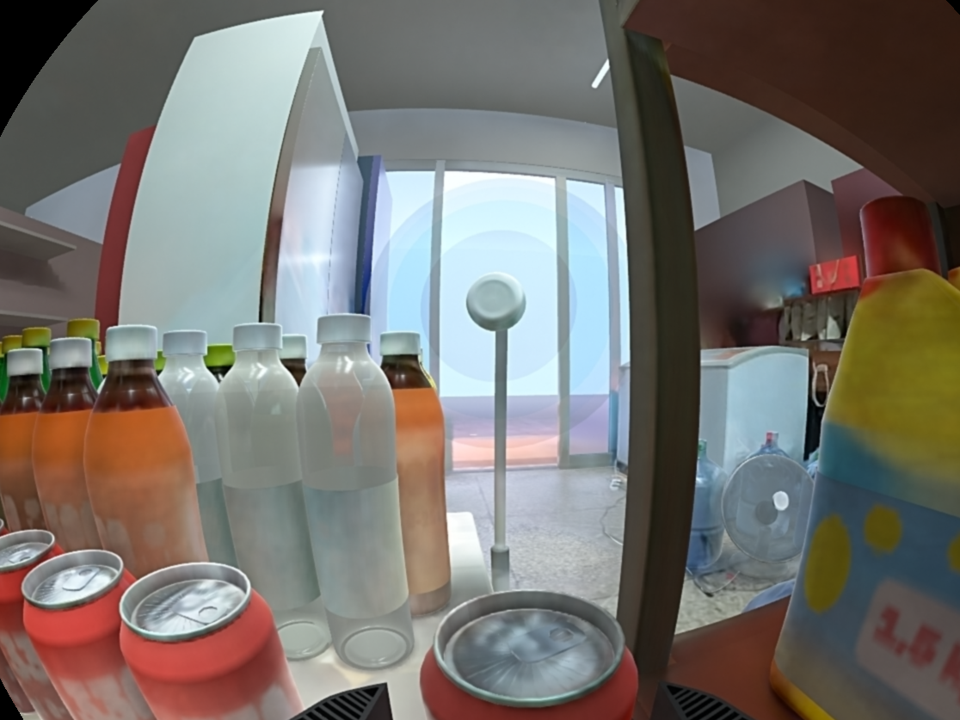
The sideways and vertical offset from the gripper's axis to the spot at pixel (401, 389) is 8.2 cm left and 10.9 cm up.
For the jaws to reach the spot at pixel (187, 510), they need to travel 16.5 cm left, 4.5 cm up and 3.5 cm forward.
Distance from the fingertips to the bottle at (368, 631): 13.6 cm.
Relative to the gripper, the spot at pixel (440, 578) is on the left.
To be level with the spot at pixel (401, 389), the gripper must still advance 15.5 cm.
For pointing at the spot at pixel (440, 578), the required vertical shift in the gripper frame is down.
